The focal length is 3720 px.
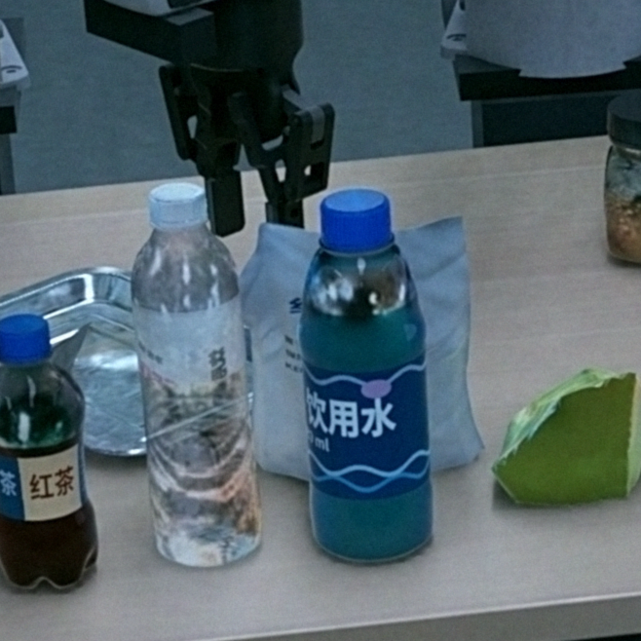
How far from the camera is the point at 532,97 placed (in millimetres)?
2760

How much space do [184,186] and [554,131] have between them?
776 mm

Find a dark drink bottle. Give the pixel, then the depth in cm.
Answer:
(56, 544), 205.6 cm

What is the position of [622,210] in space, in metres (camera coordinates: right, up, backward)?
(0.197, 0.071, -2.426)

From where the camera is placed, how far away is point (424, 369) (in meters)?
2.057

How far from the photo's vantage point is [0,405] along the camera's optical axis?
6.649 feet

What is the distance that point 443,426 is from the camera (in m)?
2.166

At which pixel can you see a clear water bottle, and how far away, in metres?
(228, 523), 2.076 metres

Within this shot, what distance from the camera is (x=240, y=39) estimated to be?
2.138 meters

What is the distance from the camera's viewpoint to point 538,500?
213.3 centimetres

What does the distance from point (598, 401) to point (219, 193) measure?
28.3cm

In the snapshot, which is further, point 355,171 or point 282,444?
point 355,171

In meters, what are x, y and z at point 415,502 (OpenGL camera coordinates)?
(0.053, -0.101, -2.073)

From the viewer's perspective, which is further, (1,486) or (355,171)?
(355,171)

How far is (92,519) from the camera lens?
2.072m

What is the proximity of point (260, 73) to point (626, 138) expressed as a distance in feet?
1.163

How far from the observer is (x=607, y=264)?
2.456 m

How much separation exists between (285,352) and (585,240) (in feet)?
1.376

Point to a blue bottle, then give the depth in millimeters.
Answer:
[369,515], 2065 millimeters
